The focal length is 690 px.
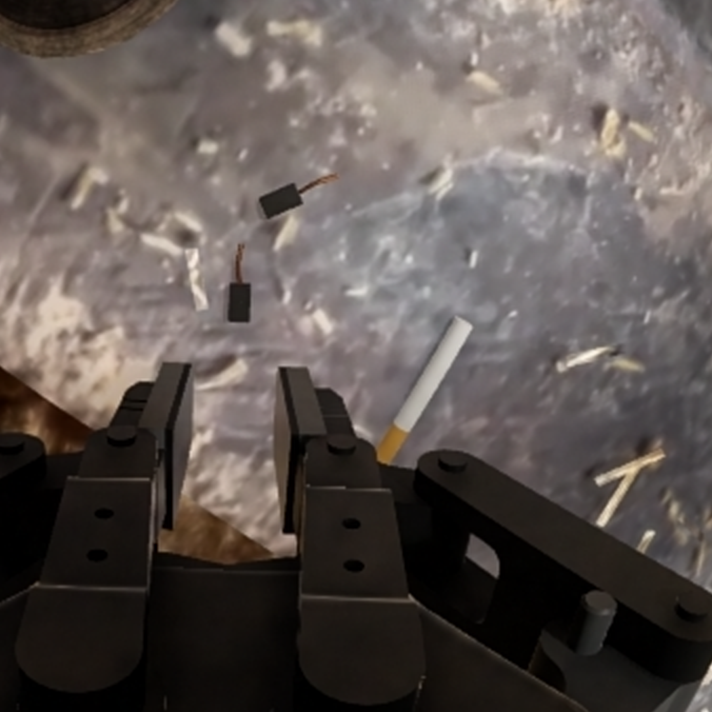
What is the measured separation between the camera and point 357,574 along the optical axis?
0.08m

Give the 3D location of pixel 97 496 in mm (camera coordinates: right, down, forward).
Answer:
(-33, 19, 86)

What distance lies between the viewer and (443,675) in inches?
2.81

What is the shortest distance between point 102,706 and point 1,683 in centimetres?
1.5

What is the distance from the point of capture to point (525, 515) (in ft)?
0.34

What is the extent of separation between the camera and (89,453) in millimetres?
106

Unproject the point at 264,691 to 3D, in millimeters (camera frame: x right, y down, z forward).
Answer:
(-8, 35, 66)

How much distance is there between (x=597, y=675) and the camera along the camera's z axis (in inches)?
3.14

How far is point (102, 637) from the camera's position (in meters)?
0.06

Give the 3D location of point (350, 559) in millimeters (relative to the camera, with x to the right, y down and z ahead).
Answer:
(0, 24, 81)

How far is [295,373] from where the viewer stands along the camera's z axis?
0.496 feet

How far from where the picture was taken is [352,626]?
0.07 metres

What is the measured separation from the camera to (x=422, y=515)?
113 mm

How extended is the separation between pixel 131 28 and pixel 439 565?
0.562ft

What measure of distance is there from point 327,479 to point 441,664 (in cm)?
4.1
